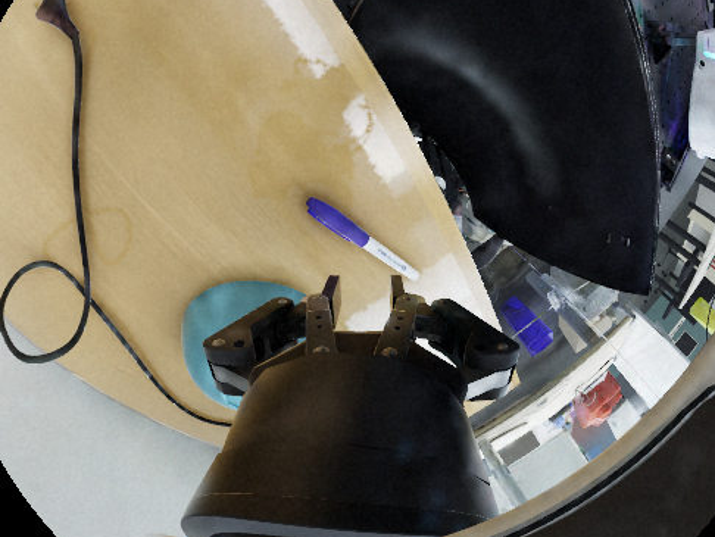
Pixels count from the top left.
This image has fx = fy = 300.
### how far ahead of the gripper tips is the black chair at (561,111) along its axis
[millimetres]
I'd say 40 mm.

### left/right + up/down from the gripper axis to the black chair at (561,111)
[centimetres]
It's 17.0 cm right and 14.2 cm up in the gripper's frame.

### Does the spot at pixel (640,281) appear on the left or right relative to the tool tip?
Right, judging by the image.

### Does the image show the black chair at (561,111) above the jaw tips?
Yes.

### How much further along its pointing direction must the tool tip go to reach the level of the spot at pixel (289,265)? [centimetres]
It's 5.2 cm.

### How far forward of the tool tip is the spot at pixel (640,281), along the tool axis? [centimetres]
7.1 cm in the pointing direction.

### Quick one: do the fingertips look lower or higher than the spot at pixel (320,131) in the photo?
The fingertips are lower in the photo.

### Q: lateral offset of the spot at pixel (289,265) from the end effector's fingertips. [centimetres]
It's 7.0 cm left.

